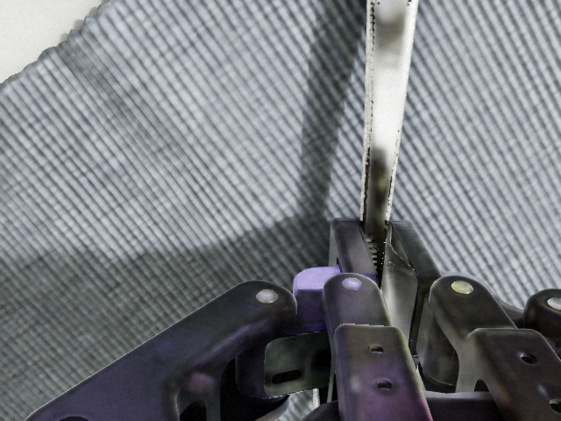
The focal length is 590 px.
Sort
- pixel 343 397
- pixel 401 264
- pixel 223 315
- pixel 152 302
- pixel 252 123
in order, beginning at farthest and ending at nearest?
1. pixel 152 302
2. pixel 252 123
3. pixel 401 264
4. pixel 223 315
5. pixel 343 397

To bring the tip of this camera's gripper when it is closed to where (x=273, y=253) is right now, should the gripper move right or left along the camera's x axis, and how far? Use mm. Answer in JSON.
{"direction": "left", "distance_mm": 27}

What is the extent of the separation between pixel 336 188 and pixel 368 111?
3.2 cm

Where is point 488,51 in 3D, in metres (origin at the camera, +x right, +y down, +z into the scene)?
(0.056, -0.043, 0.161)

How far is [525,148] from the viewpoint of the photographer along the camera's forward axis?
0.559ft

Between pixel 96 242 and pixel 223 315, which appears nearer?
pixel 223 315

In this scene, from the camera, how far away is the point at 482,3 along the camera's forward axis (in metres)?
0.156

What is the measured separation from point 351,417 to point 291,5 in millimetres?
112

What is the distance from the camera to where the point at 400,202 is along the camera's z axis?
0.177 m

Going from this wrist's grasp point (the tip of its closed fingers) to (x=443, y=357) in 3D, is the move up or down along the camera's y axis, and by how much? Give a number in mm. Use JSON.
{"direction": "down", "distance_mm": 20}

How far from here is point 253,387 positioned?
0.121 m

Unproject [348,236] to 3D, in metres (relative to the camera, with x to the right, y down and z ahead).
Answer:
(0.018, 0.007, 0.153)

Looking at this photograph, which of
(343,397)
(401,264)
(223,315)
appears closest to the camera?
(343,397)

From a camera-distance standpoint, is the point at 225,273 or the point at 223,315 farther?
the point at 225,273

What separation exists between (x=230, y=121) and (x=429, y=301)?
7.4cm

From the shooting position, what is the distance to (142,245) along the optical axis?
0.599ft

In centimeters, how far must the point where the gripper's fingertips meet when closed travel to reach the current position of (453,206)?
3.0

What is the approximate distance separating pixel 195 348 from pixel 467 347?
0.048 m

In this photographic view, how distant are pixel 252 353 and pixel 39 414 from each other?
0.145 ft

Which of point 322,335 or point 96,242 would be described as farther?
point 96,242

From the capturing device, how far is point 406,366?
9.2 cm

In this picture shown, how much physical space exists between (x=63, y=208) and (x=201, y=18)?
70mm

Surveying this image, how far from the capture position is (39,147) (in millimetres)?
171

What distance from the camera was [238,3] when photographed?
0.513 ft

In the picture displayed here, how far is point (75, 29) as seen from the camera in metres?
0.161

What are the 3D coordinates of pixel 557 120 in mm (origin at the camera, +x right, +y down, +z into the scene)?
(78, -25, 167)

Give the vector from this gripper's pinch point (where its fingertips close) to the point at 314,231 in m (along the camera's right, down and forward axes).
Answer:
(-0.014, -0.005, 0.009)
